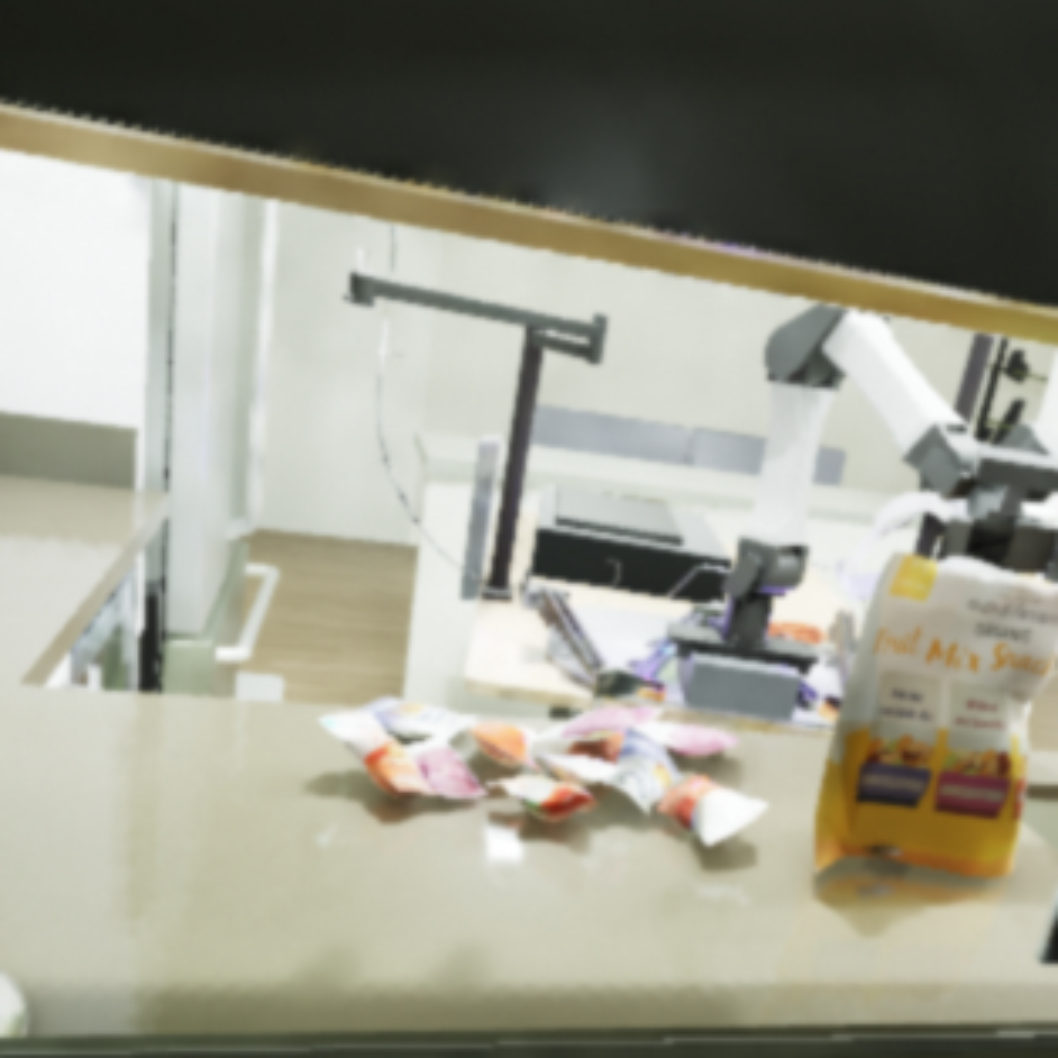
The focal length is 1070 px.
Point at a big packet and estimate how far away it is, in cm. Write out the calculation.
Location: (968, 678)
Opposite edges: (908, 862), (979, 559)
Apparent span = √((979 − 908)² + (862 − 559)²) = 311 px
Real span ≈ 26.4 cm
Depth = focal length × real span ÷ apparent span = 1070 × 26.4 ÷ 311 = 90.8 cm
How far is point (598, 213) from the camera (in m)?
0.346
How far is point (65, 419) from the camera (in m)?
1.727
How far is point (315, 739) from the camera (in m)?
0.961
